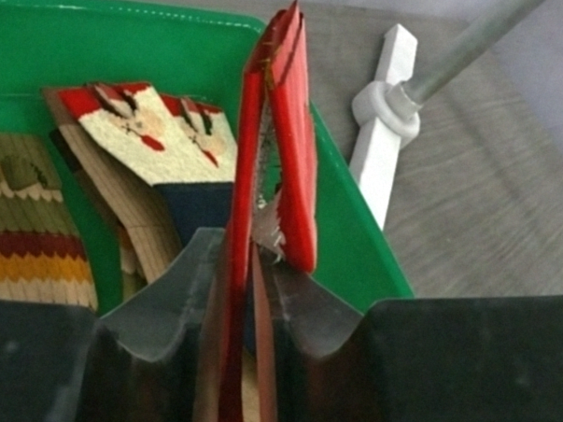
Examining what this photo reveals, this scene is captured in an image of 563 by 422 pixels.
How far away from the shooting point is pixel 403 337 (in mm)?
35

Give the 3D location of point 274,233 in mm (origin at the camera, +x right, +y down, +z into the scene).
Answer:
(-1, 4, 114)

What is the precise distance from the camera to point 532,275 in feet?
1.841

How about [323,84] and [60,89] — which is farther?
[323,84]

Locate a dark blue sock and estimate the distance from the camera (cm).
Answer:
[185,199], 27.3 cm

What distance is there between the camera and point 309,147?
0.135 meters

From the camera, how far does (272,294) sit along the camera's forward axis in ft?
0.332

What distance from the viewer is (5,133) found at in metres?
0.274

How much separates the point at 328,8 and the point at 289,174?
20.71 inches

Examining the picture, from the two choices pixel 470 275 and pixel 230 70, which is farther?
pixel 470 275

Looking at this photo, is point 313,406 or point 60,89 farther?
point 60,89

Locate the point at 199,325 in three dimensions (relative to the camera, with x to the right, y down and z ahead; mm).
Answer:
(-11, 16, 84)

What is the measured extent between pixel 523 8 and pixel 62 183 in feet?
1.116

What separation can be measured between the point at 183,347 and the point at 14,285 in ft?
0.573

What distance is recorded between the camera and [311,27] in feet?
1.788

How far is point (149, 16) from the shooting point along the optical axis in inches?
12.17

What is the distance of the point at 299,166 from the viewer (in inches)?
4.25

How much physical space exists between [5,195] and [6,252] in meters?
0.034
